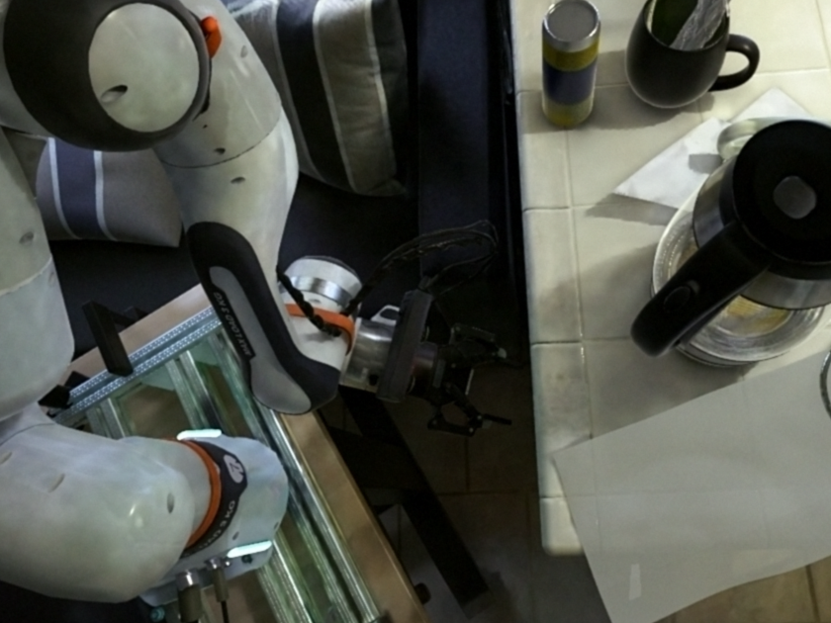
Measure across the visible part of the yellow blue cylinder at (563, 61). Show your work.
Actual size ~ 5.6 cm
Endpoints: (542, 61), (597, 61)
Apparent size = 597 - 542 = 55 px
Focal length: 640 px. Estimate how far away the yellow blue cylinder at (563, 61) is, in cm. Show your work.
Distance = focal length * actual size / apparent size = 640 * 5.6 / 55 = 65.2 cm
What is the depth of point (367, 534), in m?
0.824
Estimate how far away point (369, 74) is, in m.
1.035
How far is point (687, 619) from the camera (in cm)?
140.8
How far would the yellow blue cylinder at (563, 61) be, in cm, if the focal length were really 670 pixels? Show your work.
Distance = focal length * actual size / apparent size = 670 * 5.6 / 55 = 68.2 cm
